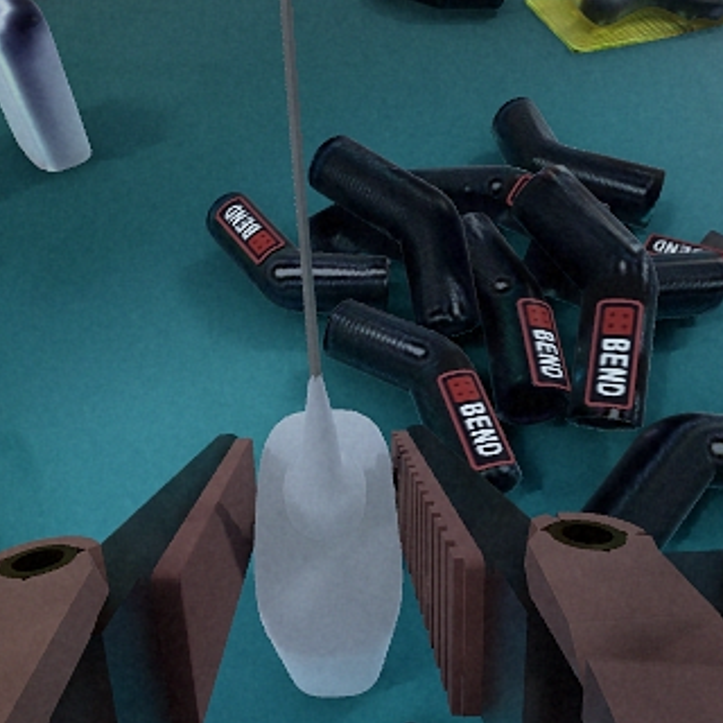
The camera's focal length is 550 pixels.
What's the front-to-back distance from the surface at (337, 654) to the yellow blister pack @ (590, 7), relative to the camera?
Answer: approximately 27.0 centimetres
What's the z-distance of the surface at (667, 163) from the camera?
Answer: approximately 28.8 centimetres
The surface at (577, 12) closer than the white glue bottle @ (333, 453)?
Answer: no
